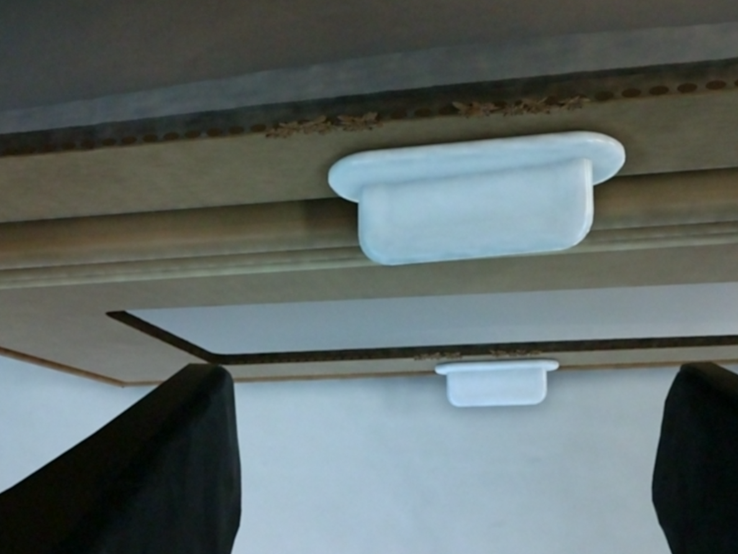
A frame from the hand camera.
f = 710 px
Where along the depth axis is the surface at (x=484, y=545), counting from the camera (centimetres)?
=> 23.5 cm from the camera.
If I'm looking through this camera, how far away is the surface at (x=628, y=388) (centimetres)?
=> 24.0 cm or so.
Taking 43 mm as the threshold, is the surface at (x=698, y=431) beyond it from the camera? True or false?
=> true
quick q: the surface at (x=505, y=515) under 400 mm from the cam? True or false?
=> true
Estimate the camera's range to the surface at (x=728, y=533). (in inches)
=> About 3.1 in from the camera.
